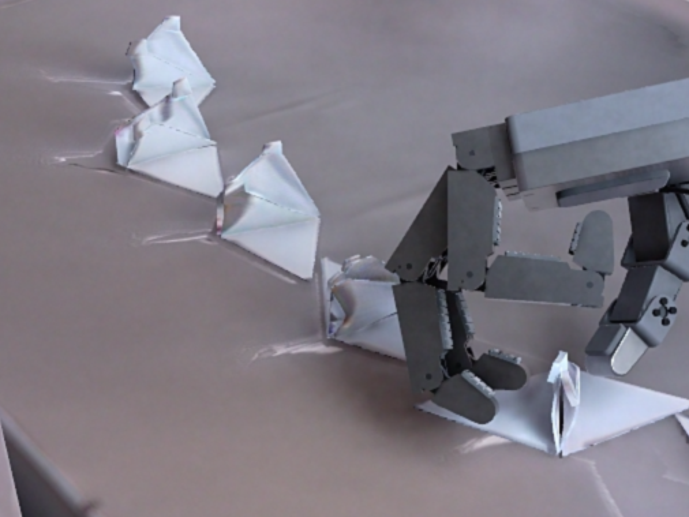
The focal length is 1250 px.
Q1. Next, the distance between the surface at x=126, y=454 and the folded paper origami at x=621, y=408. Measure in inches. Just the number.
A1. 9.8

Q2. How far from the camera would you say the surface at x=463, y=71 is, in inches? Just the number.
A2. 38.2

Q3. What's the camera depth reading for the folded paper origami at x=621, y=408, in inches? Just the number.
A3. 24.8

